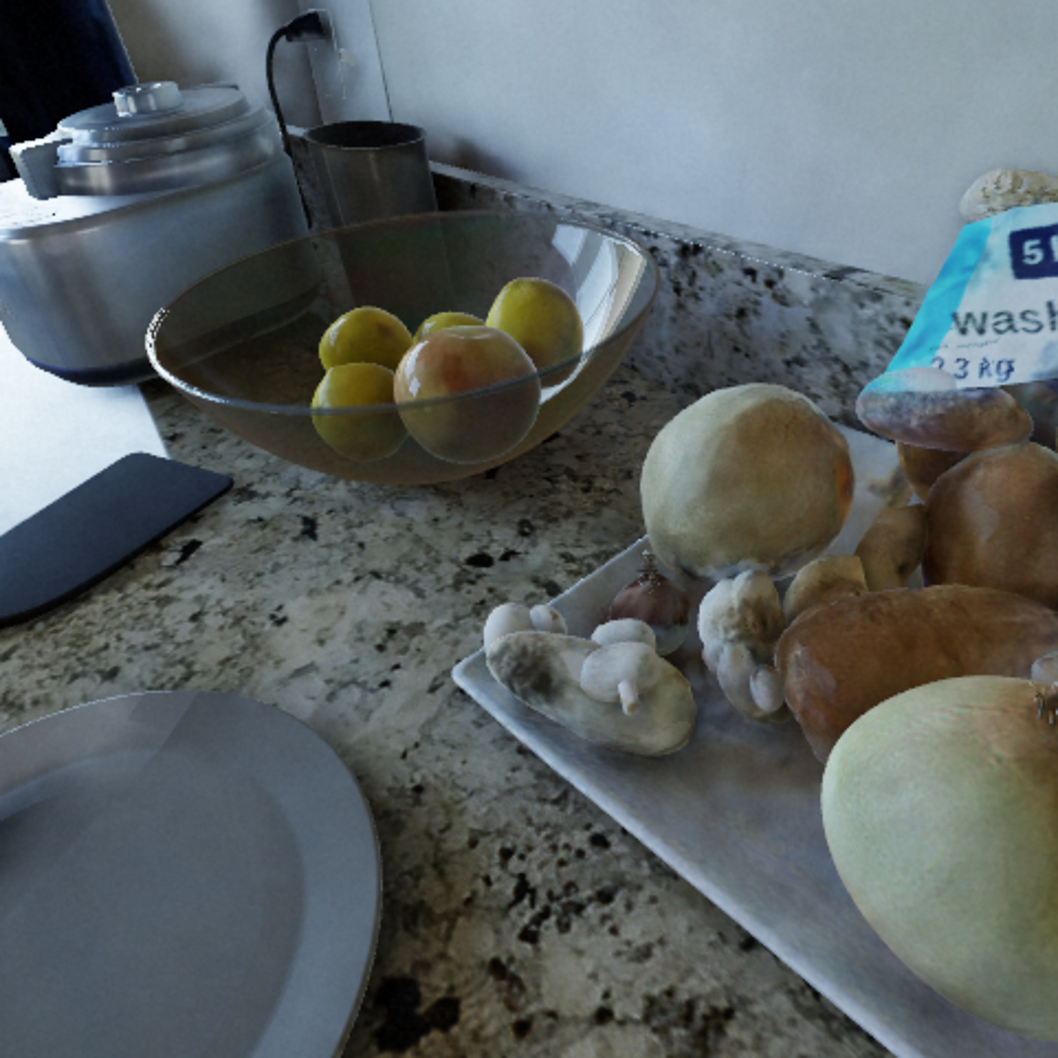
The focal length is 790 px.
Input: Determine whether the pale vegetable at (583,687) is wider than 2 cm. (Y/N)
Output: Y
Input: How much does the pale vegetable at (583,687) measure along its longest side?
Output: About 7.9 cm
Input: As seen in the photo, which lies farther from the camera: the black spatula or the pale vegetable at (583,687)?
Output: The black spatula
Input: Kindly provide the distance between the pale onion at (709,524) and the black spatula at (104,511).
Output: About 37.1 cm
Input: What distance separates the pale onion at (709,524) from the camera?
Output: About 31.5 cm
